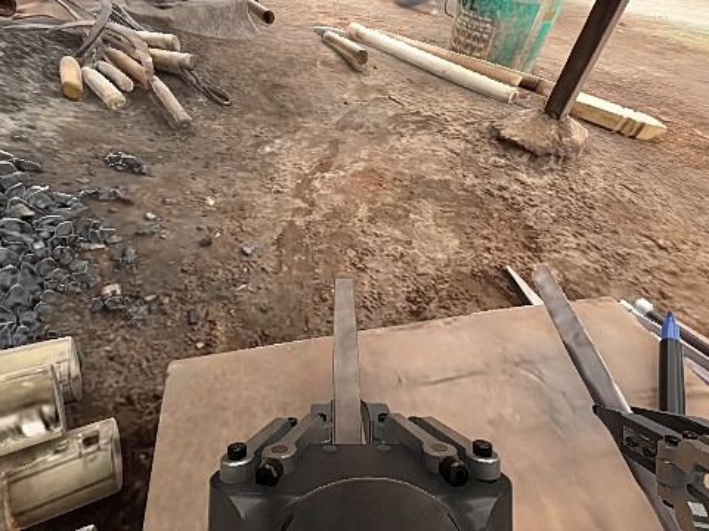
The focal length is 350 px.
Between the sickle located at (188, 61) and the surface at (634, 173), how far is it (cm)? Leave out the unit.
99.1
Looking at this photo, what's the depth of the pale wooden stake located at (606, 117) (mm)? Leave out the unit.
926
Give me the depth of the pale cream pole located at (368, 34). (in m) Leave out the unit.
1.292
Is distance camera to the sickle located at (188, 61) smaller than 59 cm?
no
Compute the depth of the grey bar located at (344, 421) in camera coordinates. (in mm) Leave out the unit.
203
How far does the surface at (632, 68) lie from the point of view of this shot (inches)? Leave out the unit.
55.8
